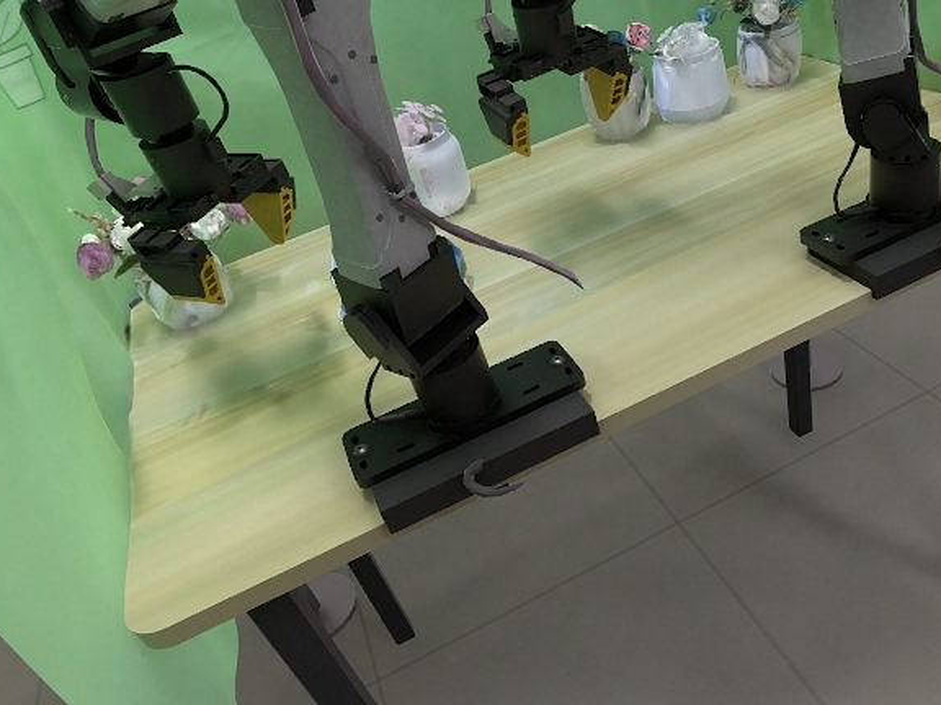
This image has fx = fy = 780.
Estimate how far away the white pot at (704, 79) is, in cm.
101.9
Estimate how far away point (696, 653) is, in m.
1.263
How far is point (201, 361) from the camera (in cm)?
85.0
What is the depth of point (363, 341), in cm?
57.3
